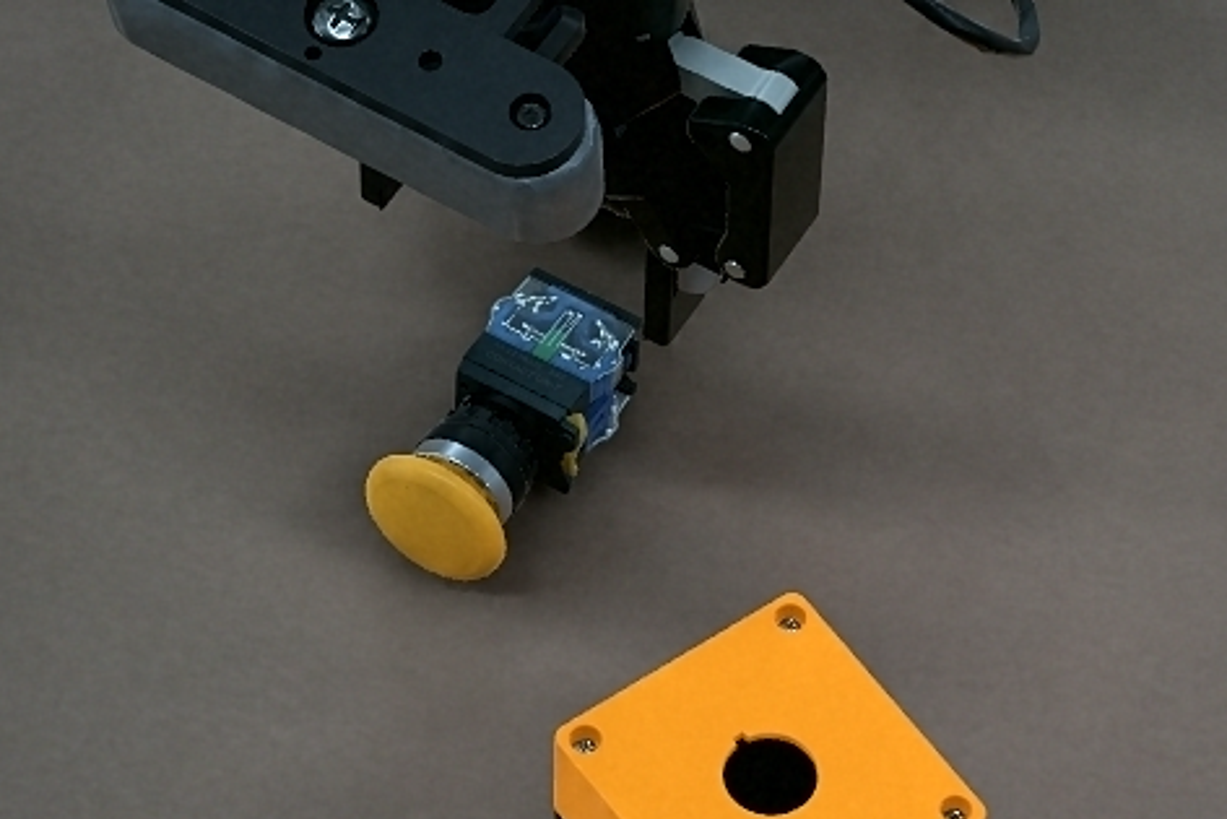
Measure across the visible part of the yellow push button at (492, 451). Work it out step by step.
Real size ≈ 8.5 cm
Opposite edges: (412, 561), (604, 299)
Apparent size = √((604 - 412)² + (561 - 299)²) = 325 px
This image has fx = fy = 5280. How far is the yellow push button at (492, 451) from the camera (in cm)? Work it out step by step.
Depth = focal length × real size / apparent size = 5280 × 8.5 / 325 = 138.1 cm
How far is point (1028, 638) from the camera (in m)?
1.347
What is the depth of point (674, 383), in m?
1.382
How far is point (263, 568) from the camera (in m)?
1.342
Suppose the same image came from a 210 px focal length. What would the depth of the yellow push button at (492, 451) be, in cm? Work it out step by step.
Depth = focal length × real size / apparent size = 210 × 8.5 / 325 = 5.5 cm
